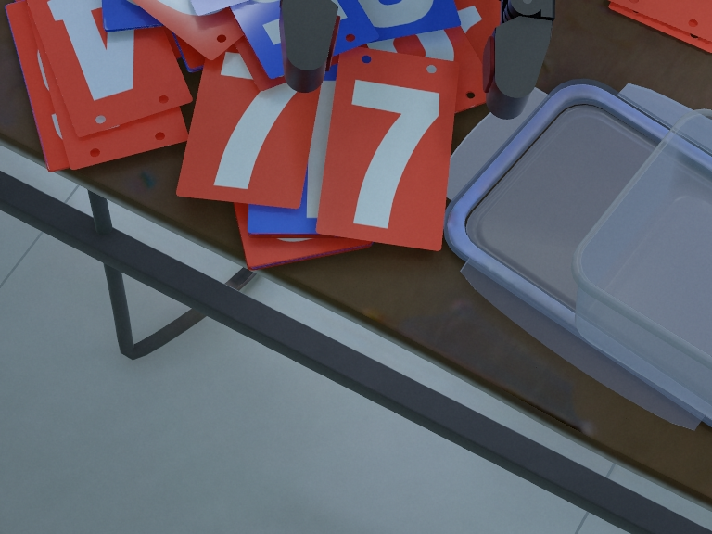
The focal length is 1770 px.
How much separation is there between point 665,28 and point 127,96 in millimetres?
362

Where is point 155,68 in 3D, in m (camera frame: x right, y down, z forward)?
(-0.132, -0.131, 1.171)

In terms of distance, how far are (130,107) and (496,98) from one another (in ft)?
0.796

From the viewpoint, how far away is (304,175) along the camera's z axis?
111.8cm

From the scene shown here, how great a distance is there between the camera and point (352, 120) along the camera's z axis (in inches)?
44.60

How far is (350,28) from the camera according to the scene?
1.161m

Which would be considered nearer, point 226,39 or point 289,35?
point 289,35

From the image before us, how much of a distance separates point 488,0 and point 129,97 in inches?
9.93

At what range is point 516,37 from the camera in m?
1.085

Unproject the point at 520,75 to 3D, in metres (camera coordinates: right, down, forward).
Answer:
(0.100, -0.116, 1.078)

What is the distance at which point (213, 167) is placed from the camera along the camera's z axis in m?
1.122

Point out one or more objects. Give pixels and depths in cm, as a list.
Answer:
- red card [402,207]: 110.9 cm

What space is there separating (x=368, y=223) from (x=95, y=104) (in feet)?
0.665

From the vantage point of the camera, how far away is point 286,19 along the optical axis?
42.36 inches

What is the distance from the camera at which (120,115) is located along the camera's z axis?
115.2 cm

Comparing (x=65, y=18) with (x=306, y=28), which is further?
(x=65, y=18)

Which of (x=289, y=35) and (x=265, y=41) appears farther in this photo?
(x=265, y=41)

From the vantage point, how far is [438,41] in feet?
3.888
